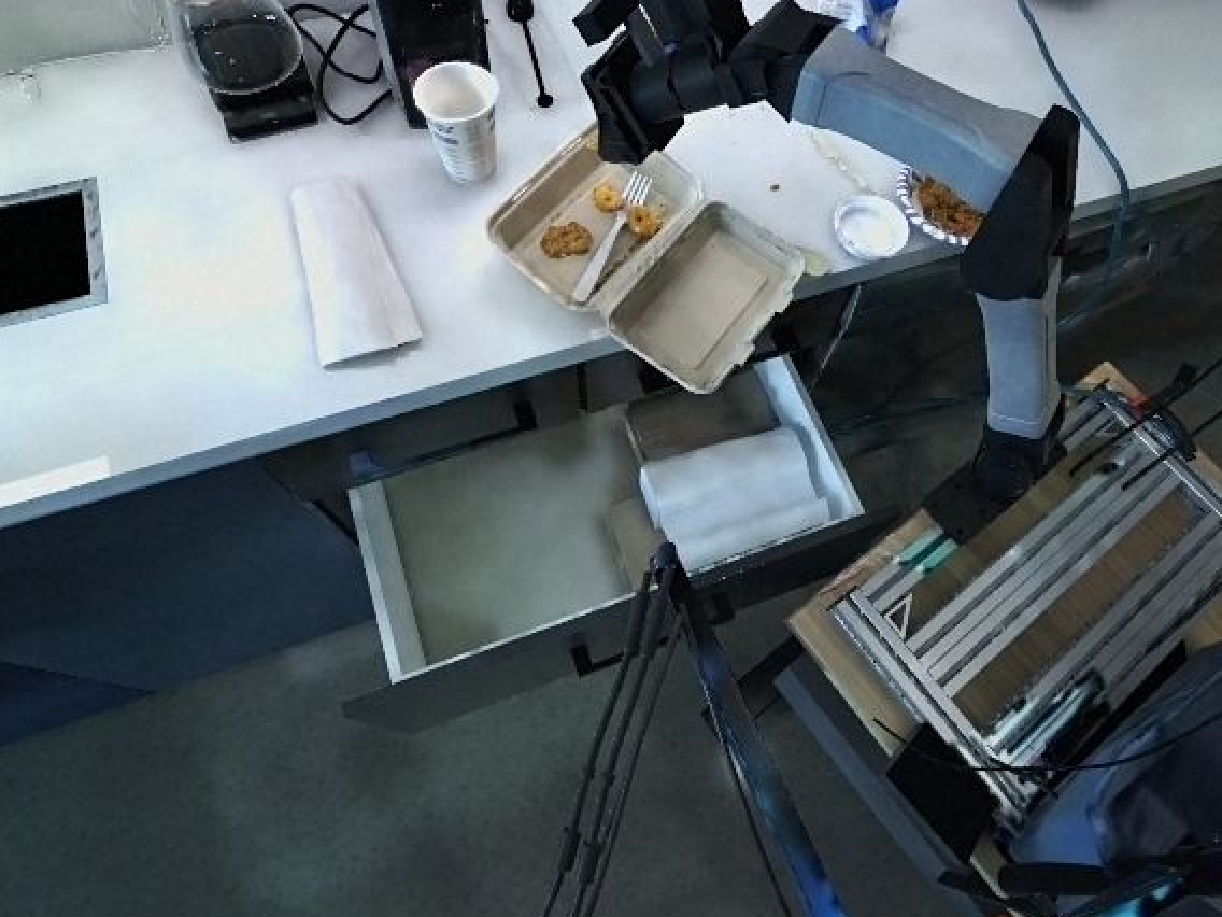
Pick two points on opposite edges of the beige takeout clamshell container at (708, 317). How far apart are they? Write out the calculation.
Actual span ≈ 31.8 cm
Opposite edges: (535, 167), (758, 335)
Span in pixels = sqrt((758 - 535)^2 + (335 - 167)^2) = 279 px
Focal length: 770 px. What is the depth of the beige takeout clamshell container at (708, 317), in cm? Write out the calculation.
Distance = focal length * actual span / span in pixels = 770 * 31.8 / 279 = 87.8 cm
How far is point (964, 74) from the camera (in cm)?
109.5
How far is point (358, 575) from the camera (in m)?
1.277
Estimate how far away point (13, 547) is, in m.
0.822
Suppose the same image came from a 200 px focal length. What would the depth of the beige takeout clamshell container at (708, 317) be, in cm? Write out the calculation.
Distance = focal length * actual span / span in pixels = 200 * 31.8 / 279 = 22.8 cm
